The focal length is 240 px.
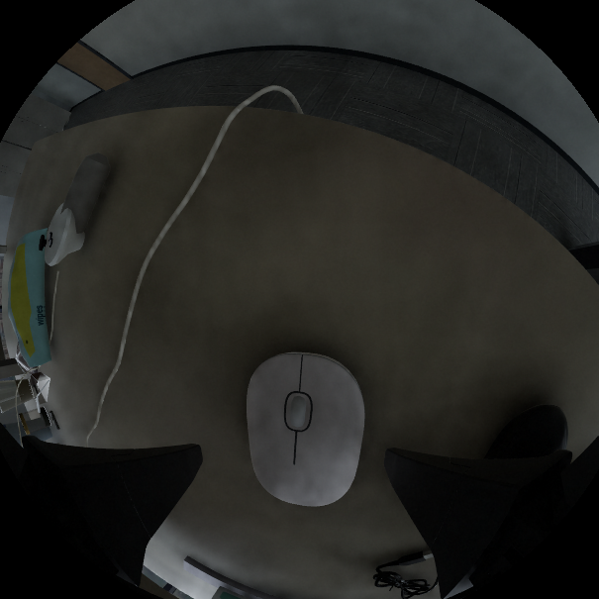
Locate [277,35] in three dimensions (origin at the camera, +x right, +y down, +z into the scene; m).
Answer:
(-0.141, -1.525, 0.727)

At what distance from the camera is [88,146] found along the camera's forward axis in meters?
0.182

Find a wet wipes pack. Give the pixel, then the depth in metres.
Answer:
(39, 318), 0.194 metres

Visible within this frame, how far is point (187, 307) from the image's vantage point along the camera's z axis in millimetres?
131

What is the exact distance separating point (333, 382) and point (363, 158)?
0.356 ft

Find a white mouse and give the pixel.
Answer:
(312,441)

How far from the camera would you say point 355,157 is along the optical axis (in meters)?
0.103

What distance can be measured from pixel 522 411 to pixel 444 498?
0.318ft

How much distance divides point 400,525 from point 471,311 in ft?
0.516

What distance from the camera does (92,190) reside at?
0.143 metres

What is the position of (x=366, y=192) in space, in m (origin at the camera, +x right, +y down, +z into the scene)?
(0.033, -0.052, 0.103)

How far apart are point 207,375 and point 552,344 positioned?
20.9 cm

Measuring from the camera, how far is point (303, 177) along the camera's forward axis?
111mm

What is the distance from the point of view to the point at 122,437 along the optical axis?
0.167 m

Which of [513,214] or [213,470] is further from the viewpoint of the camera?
[213,470]

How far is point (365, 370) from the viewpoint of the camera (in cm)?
10.7

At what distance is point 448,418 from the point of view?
96 millimetres

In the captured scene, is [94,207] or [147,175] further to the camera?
[94,207]

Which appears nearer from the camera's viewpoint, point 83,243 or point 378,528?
point 378,528
